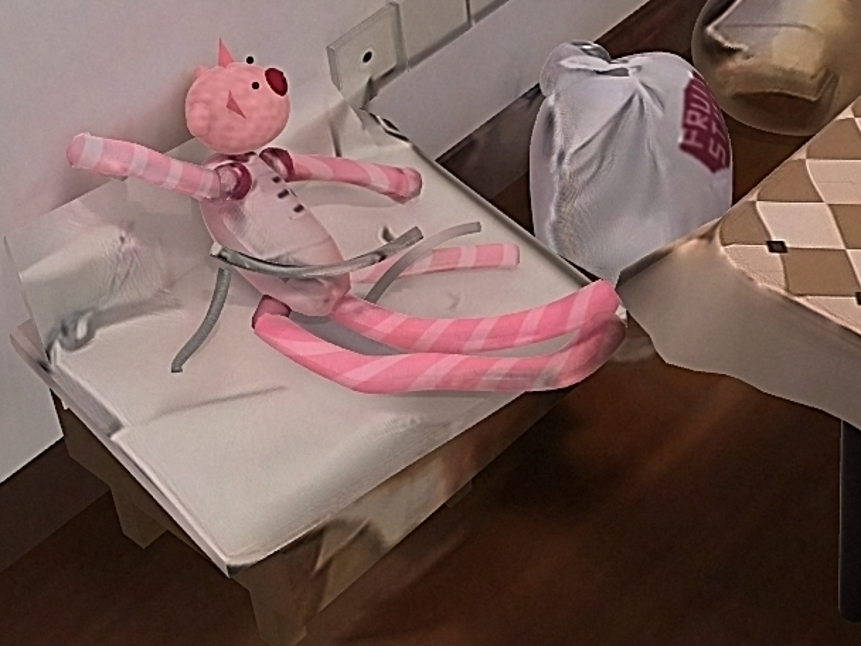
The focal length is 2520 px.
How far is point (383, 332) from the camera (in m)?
2.209
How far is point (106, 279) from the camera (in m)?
2.239
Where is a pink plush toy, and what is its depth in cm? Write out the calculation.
Location: (435, 352)
Opposite edges: (252, 326), (622, 319)
Size in the image = sqrt((622 - 252)^2 + (326 - 319)^2) = 370 px
True size: about 32.7 cm
Distance = focal length * true size / size in the image = 2520 * 32.7 / 370 = 222.7 cm
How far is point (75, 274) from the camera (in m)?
2.219
